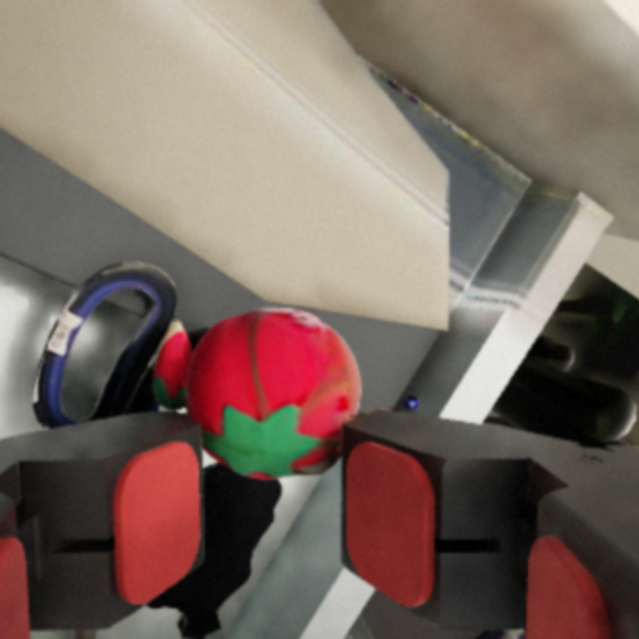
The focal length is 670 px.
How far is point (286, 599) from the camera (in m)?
0.277
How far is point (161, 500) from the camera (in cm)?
15.4
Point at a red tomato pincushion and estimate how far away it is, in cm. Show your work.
Position in the image: (263, 423)
Edges: (216, 460), (327, 325)
Span in the image = √((327 - 216)² + (460 - 325)²) = 175 px
Physical span ≈ 4.6 cm
Distance from the camera = focal length · physical span / span in the image = 670 · 4.6 / 175 = 17.6 cm
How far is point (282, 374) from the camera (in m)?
0.163
